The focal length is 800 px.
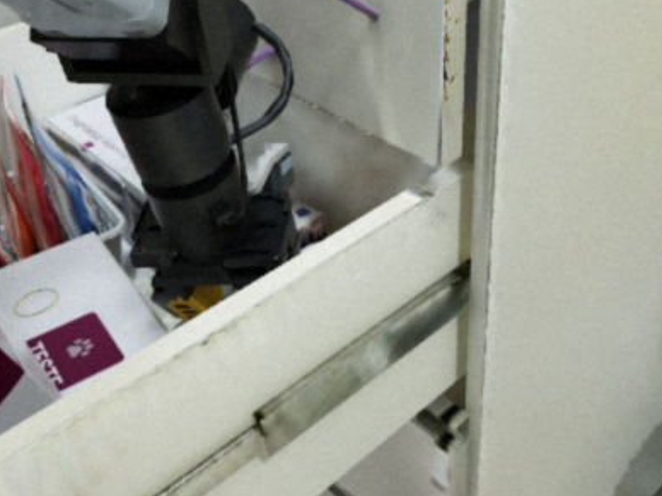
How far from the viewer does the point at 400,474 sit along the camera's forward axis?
0.749 m

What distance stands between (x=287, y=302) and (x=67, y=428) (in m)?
0.133

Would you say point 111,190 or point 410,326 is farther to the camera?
point 111,190

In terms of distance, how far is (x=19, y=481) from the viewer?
382 mm

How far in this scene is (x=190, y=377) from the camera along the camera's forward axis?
42.8 centimetres

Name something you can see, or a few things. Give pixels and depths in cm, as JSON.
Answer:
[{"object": "pouch", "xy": [7, 200], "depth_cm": 70.6}]

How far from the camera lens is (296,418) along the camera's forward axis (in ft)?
1.612

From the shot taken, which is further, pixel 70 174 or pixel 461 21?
pixel 70 174

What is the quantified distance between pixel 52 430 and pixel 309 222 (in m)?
0.316

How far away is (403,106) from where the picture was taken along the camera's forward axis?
1.530 ft

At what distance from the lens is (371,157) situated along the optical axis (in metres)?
0.585

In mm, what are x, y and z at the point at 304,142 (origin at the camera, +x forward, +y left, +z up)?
(646, 21, 86)

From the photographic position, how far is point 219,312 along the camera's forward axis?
435 mm

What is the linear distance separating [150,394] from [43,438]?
2.19 inches

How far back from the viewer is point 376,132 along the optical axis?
0.498 meters

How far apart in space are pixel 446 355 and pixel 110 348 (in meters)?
0.248

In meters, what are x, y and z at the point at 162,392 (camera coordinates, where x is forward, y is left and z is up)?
(0.420, 0.087, -0.075)

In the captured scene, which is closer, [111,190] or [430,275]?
[430,275]
